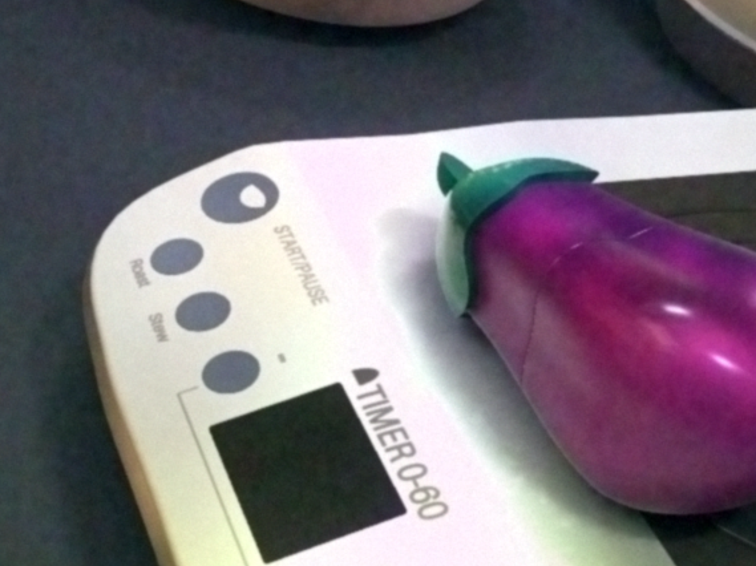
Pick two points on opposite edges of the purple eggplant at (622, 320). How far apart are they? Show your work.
True size ≈ 3.6 cm
Endpoints: (558, 447), (672, 221)
Size in pixels = sqrt((672 - 558)^2 + (447 - 221)^2) = 253 px
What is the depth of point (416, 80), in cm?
37.7
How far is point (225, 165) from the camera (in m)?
0.28
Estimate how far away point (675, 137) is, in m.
0.30
